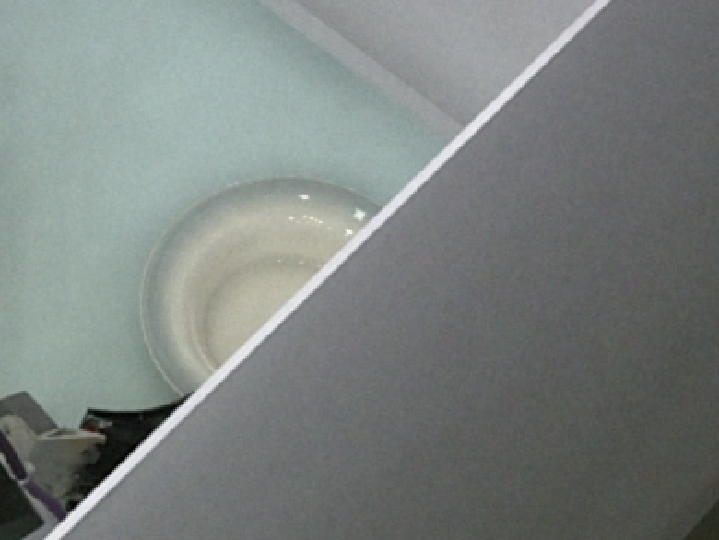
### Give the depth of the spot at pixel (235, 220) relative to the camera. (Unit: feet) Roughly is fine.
8

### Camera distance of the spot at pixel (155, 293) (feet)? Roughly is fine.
8

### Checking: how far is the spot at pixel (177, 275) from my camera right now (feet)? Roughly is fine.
8

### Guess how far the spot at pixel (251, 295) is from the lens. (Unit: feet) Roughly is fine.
8

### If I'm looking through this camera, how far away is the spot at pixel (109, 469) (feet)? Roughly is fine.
7

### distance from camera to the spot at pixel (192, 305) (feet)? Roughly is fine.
8

